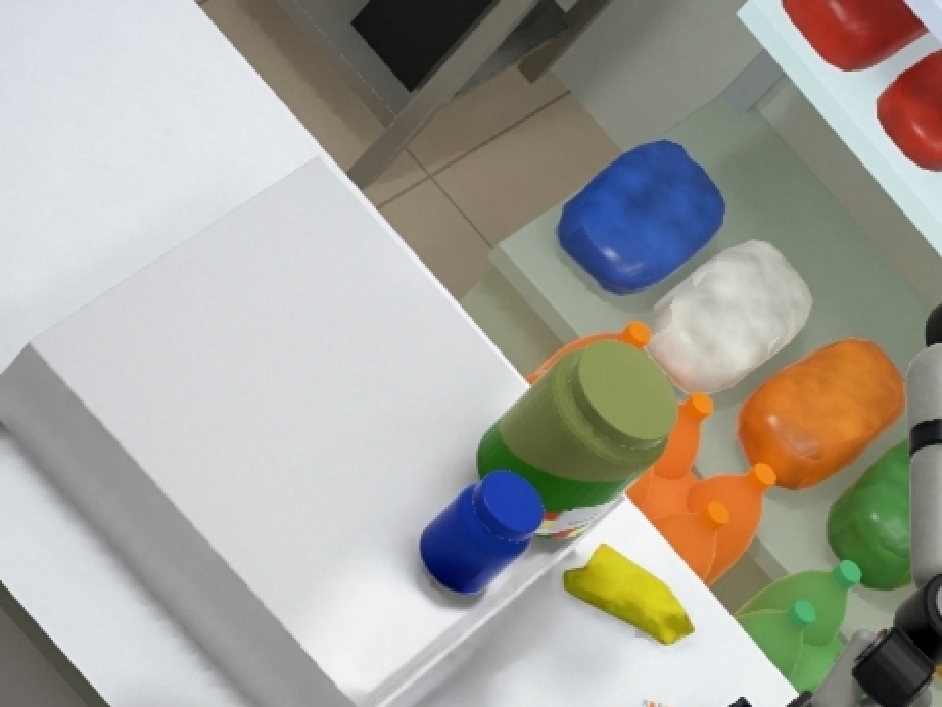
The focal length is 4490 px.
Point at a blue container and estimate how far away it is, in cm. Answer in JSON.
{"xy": [477, 513], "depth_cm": 364.2}
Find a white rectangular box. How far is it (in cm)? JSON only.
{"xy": [344, 430], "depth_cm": 372.3}
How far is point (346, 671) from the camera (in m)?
3.576
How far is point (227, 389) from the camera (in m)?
3.668
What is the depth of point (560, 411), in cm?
370.3
